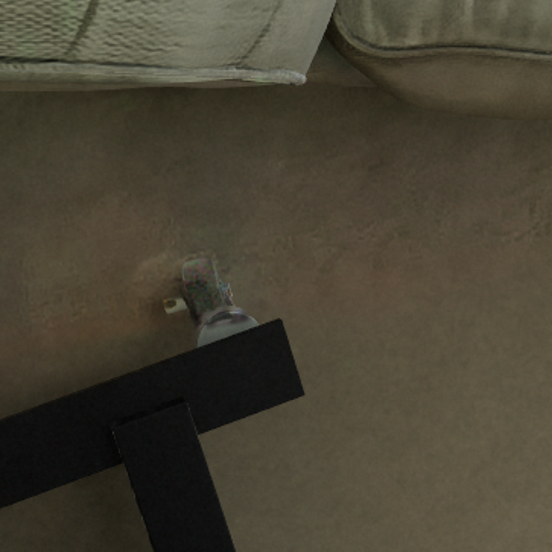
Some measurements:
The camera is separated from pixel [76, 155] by 1.25 metres.
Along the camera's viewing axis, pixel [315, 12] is 0.67 metres out.
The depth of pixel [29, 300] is 1.27 metres.
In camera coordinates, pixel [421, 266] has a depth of 1.36 metres.
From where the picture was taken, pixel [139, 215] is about 1.28 metres away.
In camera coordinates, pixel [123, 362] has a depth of 1.30 metres.
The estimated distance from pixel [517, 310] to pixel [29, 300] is 0.50 metres.
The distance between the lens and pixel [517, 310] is 1.40 metres.
